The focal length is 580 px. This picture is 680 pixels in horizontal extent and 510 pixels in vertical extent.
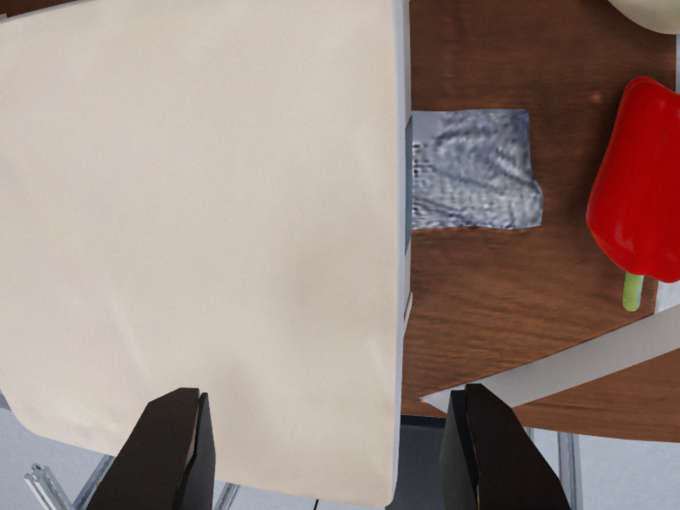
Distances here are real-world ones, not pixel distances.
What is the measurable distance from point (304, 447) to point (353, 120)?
0.10 metres

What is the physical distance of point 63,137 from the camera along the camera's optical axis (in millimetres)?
126

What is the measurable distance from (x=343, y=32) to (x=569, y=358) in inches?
7.75

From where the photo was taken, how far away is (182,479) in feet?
0.30

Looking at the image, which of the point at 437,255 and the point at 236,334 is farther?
the point at 437,255

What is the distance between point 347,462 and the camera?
160 millimetres

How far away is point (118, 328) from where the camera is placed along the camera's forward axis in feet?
0.51

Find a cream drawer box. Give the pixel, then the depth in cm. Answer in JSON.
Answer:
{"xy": [152, 230], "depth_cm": 13.3}

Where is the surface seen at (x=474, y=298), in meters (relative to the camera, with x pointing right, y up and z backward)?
(0.058, -0.018, -0.241)

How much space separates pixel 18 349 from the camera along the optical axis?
17.1cm

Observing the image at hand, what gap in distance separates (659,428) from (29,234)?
0.29 meters

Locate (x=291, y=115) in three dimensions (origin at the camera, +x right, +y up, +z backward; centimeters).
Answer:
(-0.9, 2.8, -11.1)

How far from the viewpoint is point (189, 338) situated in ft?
0.49

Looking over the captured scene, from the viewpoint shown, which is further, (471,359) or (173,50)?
(471,359)

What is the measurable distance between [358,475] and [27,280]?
0.12 m

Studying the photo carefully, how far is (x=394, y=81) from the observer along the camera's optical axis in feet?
0.34

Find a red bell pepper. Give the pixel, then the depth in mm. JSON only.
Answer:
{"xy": [670, 150], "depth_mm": 151}

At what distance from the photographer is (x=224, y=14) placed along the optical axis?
0.10 metres

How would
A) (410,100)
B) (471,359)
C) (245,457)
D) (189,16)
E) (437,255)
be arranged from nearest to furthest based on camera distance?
(189,16)
(245,457)
(410,100)
(437,255)
(471,359)
